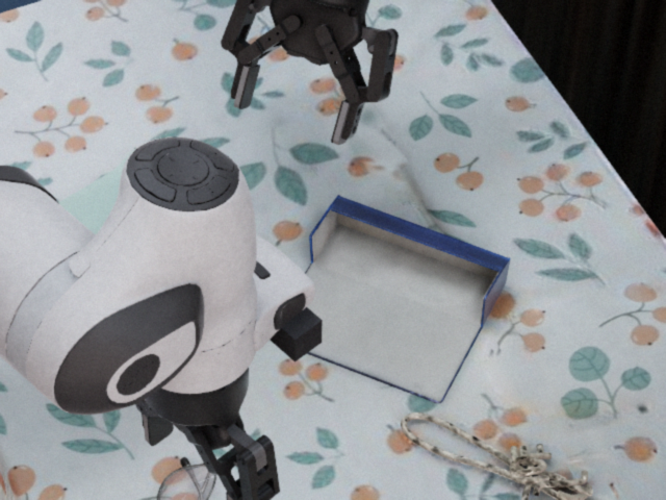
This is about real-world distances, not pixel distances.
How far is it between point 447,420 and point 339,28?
0.334 metres

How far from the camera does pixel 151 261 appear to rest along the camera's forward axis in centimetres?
127.3

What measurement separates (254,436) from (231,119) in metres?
0.350

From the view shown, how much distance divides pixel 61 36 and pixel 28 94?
0.258 feet

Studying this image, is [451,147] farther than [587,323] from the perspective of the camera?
Yes

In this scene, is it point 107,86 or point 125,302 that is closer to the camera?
point 125,302

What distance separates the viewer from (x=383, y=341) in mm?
1757

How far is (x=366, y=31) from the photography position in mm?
1744

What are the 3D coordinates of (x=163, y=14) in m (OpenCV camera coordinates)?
(-0.161, -0.224, 2.007)

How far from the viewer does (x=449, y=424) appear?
1.700 metres

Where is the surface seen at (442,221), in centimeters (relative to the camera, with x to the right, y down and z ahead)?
(9.6, -2.5, 184.4)

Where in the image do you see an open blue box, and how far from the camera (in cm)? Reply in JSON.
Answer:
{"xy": [410, 319], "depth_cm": 177.2}

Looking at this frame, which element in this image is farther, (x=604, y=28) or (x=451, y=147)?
(x=604, y=28)

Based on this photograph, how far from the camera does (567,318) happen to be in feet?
5.830

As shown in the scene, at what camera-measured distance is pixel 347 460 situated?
5.523 ft

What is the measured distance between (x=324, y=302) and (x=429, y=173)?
6.91 inches

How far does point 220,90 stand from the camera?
6.377ft

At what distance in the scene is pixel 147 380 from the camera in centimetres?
129.9
